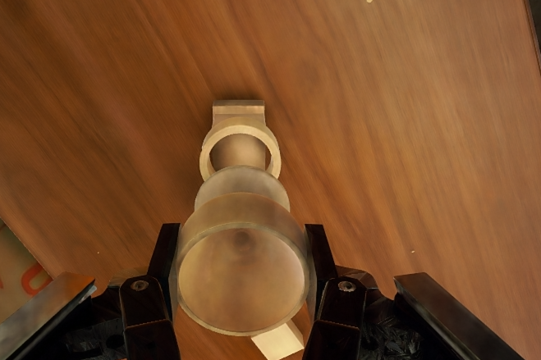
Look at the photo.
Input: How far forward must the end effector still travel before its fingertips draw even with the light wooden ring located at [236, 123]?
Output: 6.6 cm
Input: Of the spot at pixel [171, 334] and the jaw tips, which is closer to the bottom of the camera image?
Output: the spot at pixel [171, 334]
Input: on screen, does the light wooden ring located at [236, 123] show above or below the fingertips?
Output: above
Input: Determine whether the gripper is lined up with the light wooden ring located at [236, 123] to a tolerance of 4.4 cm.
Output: yep
